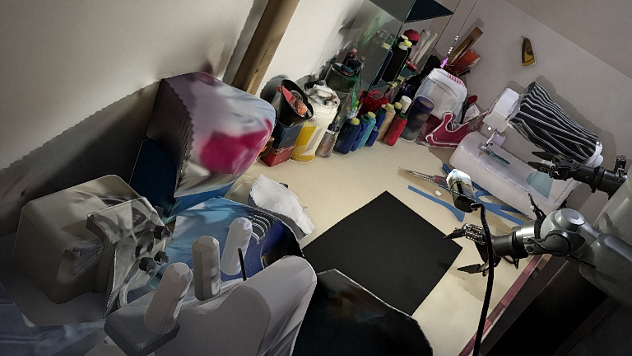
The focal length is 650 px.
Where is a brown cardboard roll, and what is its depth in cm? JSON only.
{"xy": [258, 50], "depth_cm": 138.9}
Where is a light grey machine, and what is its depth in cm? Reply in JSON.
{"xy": [219, 313], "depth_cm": 95.4}
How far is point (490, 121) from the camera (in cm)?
208.5
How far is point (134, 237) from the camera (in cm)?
113.1
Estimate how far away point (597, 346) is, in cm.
233.2
